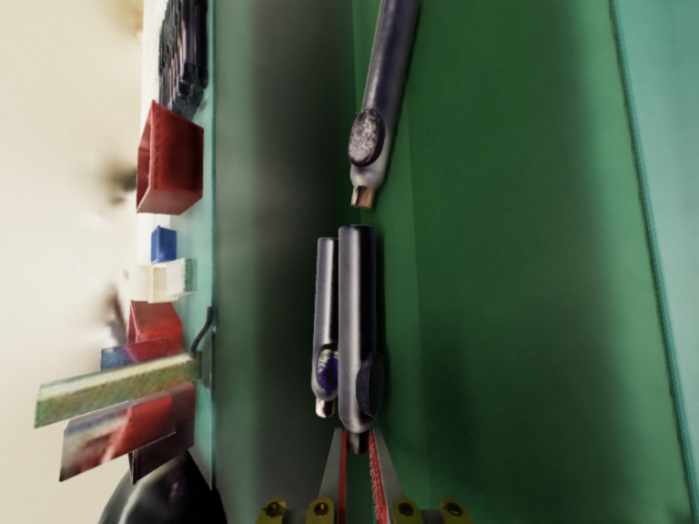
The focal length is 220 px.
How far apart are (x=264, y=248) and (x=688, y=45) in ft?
1.092

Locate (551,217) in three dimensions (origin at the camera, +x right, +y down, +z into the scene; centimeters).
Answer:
(9.9, -2.2, 11.0)

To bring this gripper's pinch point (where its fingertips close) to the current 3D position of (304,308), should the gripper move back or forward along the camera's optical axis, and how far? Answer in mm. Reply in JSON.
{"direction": "forward", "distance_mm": 92}

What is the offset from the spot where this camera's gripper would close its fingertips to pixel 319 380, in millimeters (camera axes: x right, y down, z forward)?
(-30, -32, 28)

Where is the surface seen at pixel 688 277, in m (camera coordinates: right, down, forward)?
(0.124, 0.005, 0.082)

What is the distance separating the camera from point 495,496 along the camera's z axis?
12.2 centimetres

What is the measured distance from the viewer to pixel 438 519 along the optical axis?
91 millimetres

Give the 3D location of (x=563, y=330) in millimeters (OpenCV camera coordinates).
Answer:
(102, 33, 106)

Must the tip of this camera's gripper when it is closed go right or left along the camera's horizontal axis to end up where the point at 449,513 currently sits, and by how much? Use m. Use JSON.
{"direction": "right", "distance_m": 0.034}

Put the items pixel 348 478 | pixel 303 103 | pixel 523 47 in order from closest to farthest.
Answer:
pixel 523 47, pixel 348 478, pixel 303 103

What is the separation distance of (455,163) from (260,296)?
274 millimetres

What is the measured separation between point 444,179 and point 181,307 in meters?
0.671

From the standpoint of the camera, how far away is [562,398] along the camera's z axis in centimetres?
10.6

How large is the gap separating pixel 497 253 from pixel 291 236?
0.204 metres

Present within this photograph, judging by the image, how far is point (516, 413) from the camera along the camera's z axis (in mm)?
117

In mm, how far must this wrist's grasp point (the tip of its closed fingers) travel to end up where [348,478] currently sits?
76

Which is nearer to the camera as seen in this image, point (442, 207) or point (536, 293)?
point (536, 293)

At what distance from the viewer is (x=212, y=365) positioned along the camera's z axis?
41.1cm

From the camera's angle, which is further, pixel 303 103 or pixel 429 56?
pixel 303 103

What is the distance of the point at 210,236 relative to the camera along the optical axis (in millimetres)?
432

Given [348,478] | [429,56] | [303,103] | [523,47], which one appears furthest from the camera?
[303,103]

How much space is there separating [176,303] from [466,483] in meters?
0.726

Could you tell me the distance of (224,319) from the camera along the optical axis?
1.290 feet

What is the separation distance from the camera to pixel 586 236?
0.335 ft

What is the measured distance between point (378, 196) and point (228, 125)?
0.381m

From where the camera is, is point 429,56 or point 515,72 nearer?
point 515,72

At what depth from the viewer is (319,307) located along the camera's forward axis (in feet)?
0.601
